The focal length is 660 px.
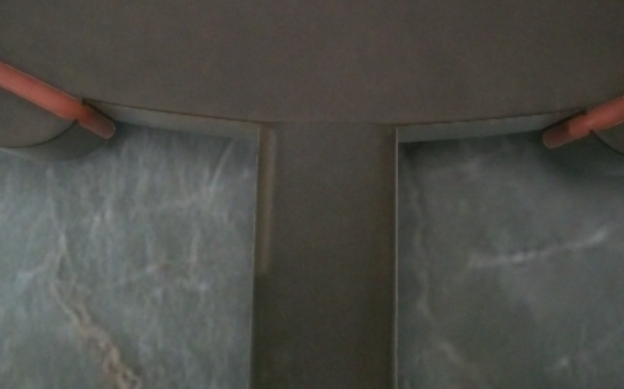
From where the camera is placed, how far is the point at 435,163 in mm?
108

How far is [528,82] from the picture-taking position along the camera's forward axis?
8.9 cm

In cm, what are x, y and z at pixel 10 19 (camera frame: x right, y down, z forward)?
(-4.2, -2.5, 8.9)

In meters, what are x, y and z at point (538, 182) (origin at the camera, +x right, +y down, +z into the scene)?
(0.036, -0.002, 0.108)

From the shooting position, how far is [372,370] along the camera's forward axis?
0.281ft

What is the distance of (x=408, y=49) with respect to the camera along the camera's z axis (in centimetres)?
9.0

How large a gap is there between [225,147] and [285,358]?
0.123 feet

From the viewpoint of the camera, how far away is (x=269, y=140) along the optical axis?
0.089m

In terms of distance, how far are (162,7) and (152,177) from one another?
30mm

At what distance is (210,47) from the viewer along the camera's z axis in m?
0.089

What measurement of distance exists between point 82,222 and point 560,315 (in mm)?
78

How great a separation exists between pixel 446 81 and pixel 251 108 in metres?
0.026

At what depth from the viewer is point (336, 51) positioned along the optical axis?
3.52 inches

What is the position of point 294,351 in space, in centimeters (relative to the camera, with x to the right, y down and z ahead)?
(-0.2, 2.0, 8.6)

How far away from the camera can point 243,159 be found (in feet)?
0.352

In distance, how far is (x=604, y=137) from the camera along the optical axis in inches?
3.51

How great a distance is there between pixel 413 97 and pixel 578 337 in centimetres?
4.8

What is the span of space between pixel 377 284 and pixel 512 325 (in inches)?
1.22
